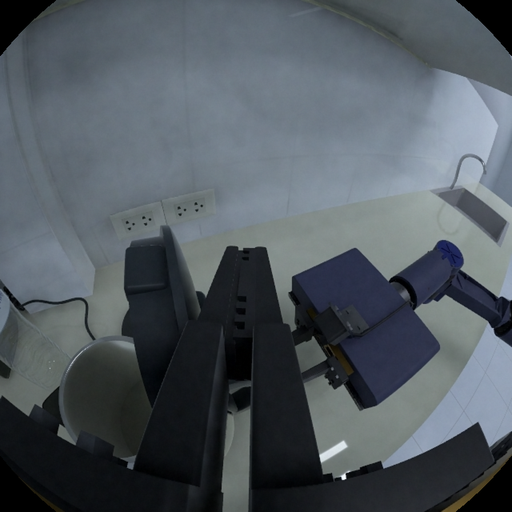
**Question:** Looking at the image, how far left or right of the fingertips is the spot at (114,94)?
(1) 24.1 centimetres left
(2) 24.1 centimetres right
**Answer:** 1

**Question:** How far is the spot at (195,75) in front of your fingers, counting only the gripper's forward direction?
(1) 12.3 centimetres
(2) 20.9 centimetres
(3) 35.5 centimetres
**Answer:** 3

**Question:** If the end effector wanted to touch the spot at (193,66), how should it shift along each of its own axes?
(1) 11.0 centimetres right, 19.9 centimetres up, 34.8 centimetres forward
(2) 11.0 centimetres left, 19.9 centimetres up, 34.8 centimetres forward
(3) 11.0 centimetres right, 19.9 centimetres down, 34.8 centimetres forward
(4) 11.0 centimetres left, 19.9 centimetres down, 34.8 centimetres forward
**Answer:** 2

**Question:** In the image from the wrist camera, what shift lines the gripper up on the spot at (195,75)?
(1) 10.7 centimetres left, 18.2 centimetres down
(2) 10.7 centimetres right, 18.2 centimetres down
(3) 10.7 centimetres right, 18.2 centimetres up
(4) 10.7 centimetres left, 18.2 centimetres up
**Answer:** 4

**Question:** What is the depth gap between the gripper fingertips and the spot at (114,94), along the approach direction only?
(1) 29.6 centimetres
(2) 15.8 centimetres
**Answer:** 1

**Question:** up/down in my cam frame to face the spot at (114,94)
(1) down
(2) up
**Answer:** 2

